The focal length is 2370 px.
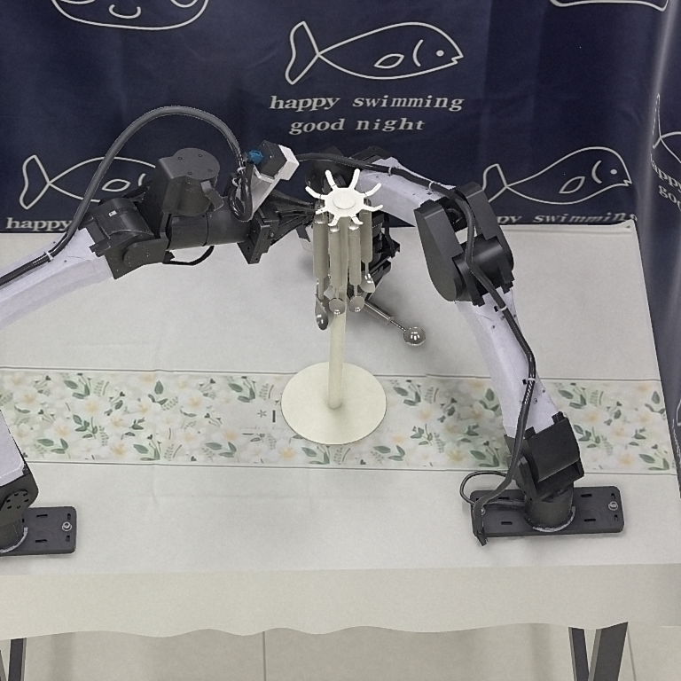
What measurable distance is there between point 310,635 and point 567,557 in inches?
35.20

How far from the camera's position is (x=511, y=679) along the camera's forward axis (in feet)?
12.630

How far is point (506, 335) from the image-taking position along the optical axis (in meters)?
3.005

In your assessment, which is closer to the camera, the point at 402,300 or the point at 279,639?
the point at 402,300

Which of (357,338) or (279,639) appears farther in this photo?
(279,639)

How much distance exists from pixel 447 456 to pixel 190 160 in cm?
64.8

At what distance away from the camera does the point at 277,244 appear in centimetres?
345.3

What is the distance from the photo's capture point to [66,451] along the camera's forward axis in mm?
3211

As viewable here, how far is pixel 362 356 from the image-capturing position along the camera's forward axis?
3318 mm

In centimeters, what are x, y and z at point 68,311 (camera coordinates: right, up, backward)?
(-38.6, 4.1, -337.0)

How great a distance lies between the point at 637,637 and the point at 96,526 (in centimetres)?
114.5

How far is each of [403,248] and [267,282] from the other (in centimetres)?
20.8

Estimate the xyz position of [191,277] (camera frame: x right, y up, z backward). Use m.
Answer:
(-0.214, 0.091, -3.412)

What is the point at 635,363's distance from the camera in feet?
10.865

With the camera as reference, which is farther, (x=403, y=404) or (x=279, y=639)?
(x=279, y=639)

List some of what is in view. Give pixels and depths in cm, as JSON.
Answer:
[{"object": "steel scoop", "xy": [323, 305], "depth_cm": 306.1}, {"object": "steel kitchen utensil", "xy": [410, 338], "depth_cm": 333.7}, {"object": "hanging kitchen utensil", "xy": [352, 229], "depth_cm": 293.4}, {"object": "white utensil rack", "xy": [345, 415], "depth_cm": 324.7}]

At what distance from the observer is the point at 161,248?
2.798m

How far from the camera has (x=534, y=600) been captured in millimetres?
3154
